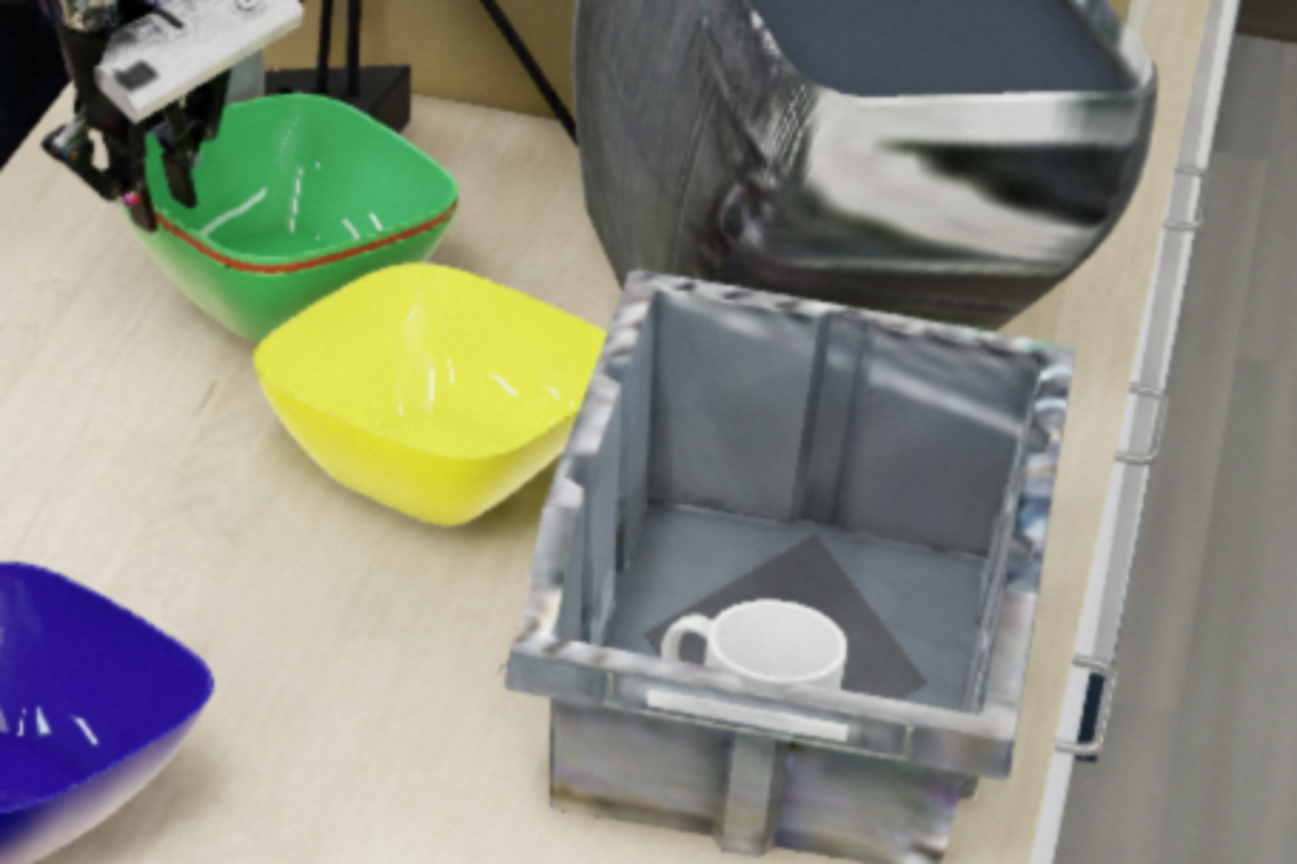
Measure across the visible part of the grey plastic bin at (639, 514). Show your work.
True size ≈ 28.2 cm
Opposite edges: (539, 535), (1034, 622)
Size in pixels = √((1034 − 539)² + (622 − 535)²) = 503 px
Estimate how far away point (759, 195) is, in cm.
257.2
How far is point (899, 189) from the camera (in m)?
2.567
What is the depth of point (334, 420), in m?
2.518
